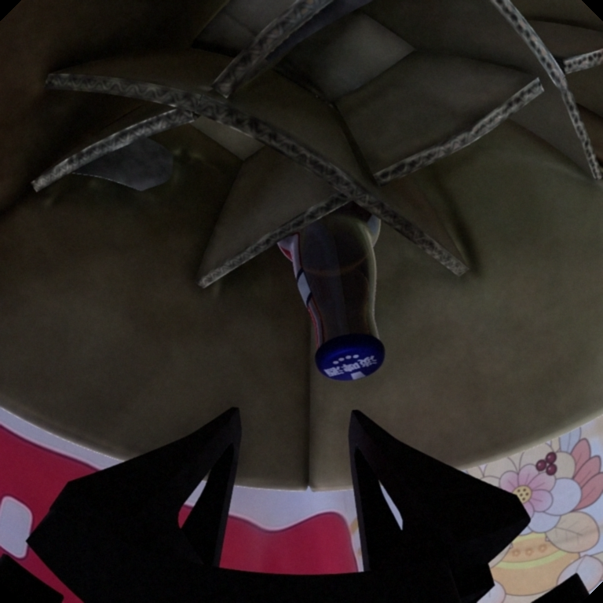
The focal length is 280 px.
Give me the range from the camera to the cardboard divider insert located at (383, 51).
I'd estimate 165 millimeters.
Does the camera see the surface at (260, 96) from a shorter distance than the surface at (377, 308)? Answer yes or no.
yes
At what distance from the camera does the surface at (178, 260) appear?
It's about 151 millimeters away.
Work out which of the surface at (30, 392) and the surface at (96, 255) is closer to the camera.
the surface at (30, 392)
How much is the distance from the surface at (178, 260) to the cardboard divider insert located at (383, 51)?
Somewhere around 232 millimeters.
